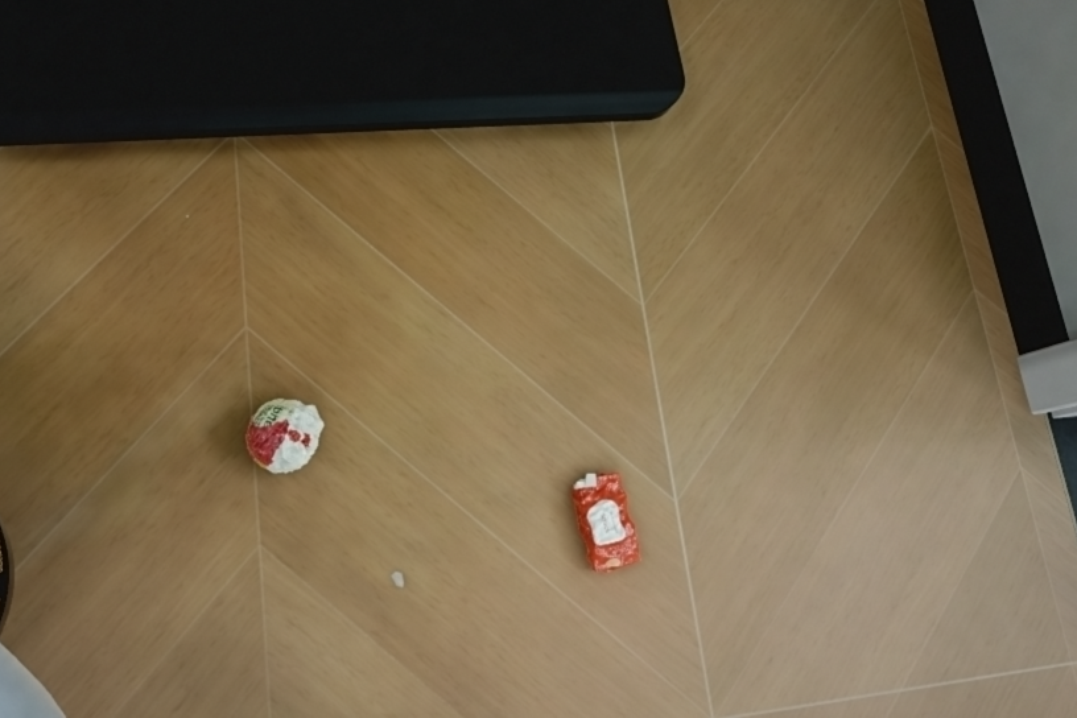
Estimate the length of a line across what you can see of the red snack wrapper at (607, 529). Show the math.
Real size ≈ 8.9 cm
Edges: (593, 474), (617, 568)
Apparent size = √((617 - 593)² + (568 - 474)²) = 97 px
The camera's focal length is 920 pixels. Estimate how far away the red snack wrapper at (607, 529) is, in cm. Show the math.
Depth = focal length · real size / apparent size = 920 · 8.9 / 97 = 84.4 cm
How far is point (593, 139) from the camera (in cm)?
98.7
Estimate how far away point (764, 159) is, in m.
1.02
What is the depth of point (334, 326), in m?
0.88
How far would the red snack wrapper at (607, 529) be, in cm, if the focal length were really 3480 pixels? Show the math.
Depth = focal length · real size / apparent size = 3480 · 8.9 / 97 = 319.3 cm
